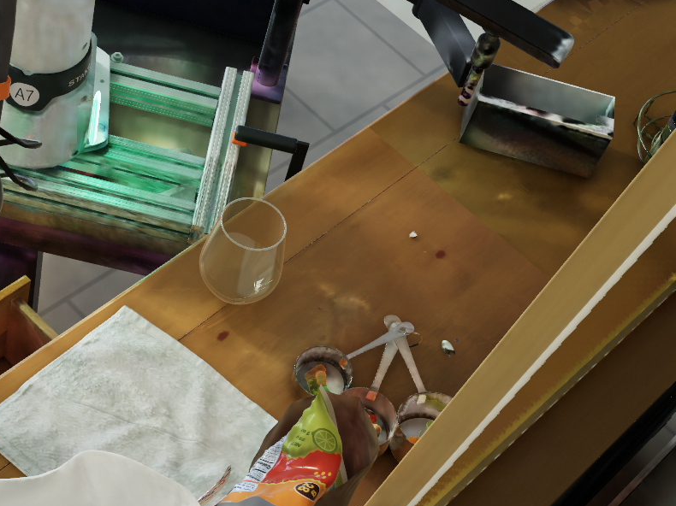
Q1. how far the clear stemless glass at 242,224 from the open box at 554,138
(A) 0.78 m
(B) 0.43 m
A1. (B)

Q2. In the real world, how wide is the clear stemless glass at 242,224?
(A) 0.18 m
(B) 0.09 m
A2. (B)

